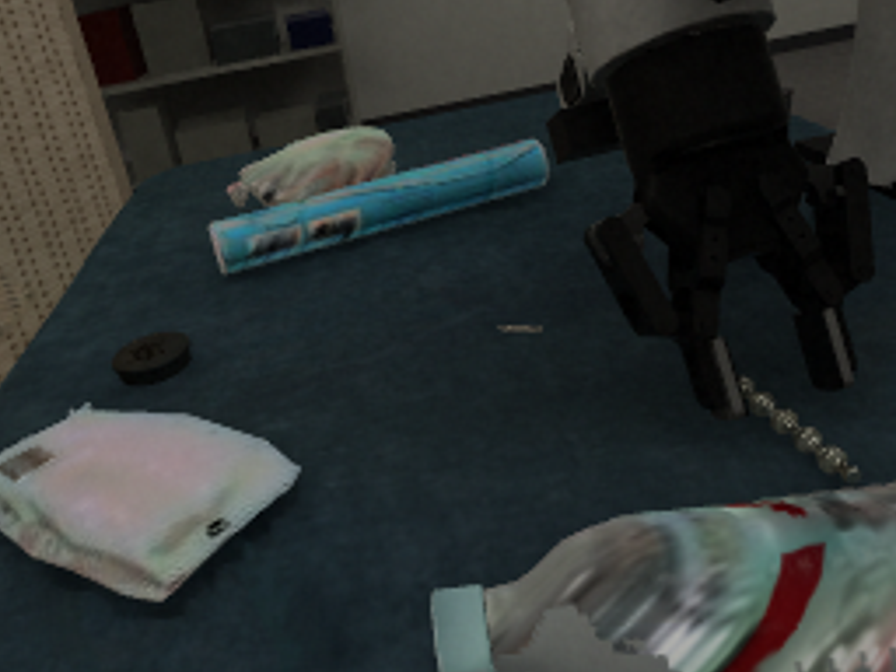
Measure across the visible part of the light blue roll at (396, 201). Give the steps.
Actual size ≈ 30.5 cm
Endpoints: (213, 249), (549, 161)
Size in pixels = √((549 - 213)² + (249 - 161)²) = 347 px
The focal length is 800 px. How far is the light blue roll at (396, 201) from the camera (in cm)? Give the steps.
Depth = focal length × actual size / size in pixels = 800 × 30.5 / 347 = 70.3 cm
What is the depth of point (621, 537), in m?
0.25
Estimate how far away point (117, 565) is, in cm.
34.6
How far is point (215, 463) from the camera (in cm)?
39.4
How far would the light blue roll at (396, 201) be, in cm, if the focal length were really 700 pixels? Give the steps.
Depth = focal length × actual size / size in pixels = 700 × 30.5 / 347 = 61.5 cm
